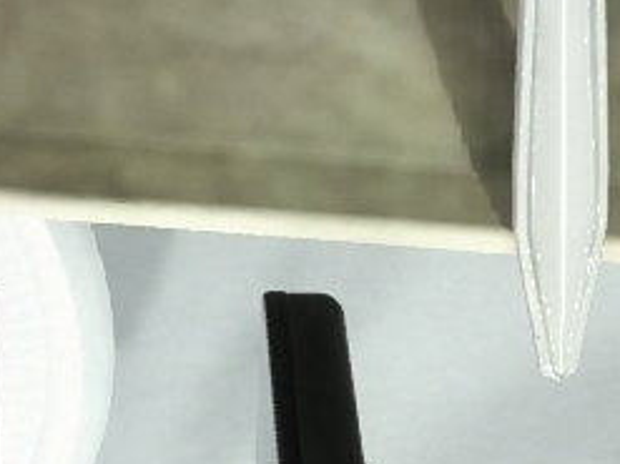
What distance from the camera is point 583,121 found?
0.215 m

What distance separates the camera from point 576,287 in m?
0.223

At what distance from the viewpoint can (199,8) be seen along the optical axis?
22.5cm

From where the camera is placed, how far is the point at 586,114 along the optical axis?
215 millimetres

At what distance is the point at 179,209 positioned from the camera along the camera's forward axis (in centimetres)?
21.5

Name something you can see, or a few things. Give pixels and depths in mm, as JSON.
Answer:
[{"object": "white plastic spoon", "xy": [548, 91], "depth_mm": 213}]

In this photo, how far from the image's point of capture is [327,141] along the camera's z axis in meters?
0.223

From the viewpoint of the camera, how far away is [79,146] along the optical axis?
0.217 metres

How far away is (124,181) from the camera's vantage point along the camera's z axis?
215 mm
